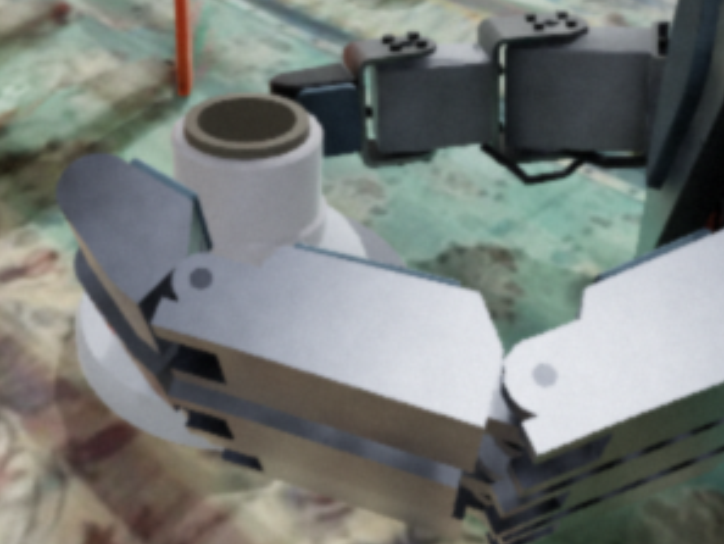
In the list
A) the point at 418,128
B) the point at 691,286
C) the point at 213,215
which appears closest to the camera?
the point at 691,286

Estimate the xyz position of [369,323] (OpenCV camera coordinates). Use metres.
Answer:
(0.001, 0.008, 0.189)

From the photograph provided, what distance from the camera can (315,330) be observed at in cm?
18.9

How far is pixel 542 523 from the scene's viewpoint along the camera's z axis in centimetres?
24.0

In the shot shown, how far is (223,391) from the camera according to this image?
211 millimetres

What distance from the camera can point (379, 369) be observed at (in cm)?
18.6

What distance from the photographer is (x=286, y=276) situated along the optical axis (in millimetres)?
193

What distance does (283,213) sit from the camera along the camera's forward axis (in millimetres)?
291

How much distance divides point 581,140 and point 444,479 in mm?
163

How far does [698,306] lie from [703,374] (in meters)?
0.012

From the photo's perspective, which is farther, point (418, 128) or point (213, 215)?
point (418, 128)

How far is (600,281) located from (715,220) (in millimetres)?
51

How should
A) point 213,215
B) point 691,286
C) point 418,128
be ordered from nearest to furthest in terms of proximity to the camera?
point 691,286 < point 213,215 < point 418,128

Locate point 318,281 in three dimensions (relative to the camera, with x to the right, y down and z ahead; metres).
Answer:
(-0.007, 0.002, 0.192)

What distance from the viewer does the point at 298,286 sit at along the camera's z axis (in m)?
0.192

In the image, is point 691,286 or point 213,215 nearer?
point 691,286

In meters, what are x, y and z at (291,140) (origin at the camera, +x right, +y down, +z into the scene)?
(-0.018, -0.033, 0.286)

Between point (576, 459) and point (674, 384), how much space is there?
2.5 cm

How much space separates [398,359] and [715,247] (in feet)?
0.187

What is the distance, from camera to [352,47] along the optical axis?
1.121ft

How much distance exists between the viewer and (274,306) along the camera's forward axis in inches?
7.50
